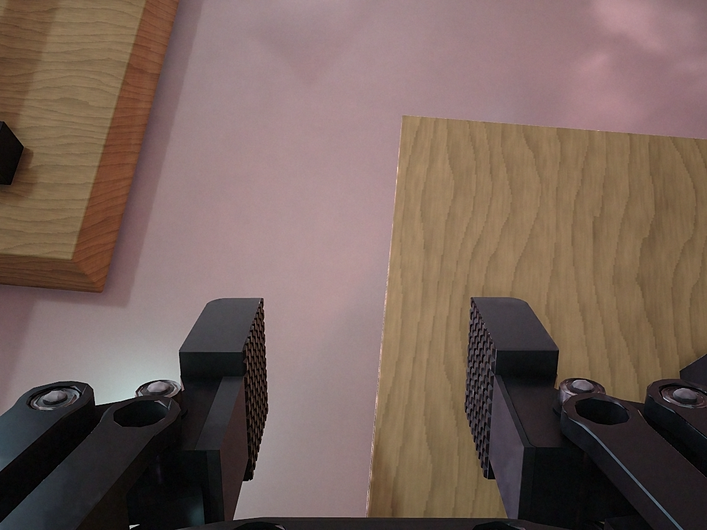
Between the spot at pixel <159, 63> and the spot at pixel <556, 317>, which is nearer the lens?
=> the spot at pixel <556, 317>
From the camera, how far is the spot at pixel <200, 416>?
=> 7.3 centimeters
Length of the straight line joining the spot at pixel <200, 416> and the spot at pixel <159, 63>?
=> 29.0 centimeters
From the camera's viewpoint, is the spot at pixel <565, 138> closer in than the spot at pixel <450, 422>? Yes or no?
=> no
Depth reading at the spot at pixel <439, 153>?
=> 16.3 centimeters
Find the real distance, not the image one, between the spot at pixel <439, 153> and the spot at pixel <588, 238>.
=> 3.9 centimeters
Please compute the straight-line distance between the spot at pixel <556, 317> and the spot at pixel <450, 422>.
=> 3.2 centimeters
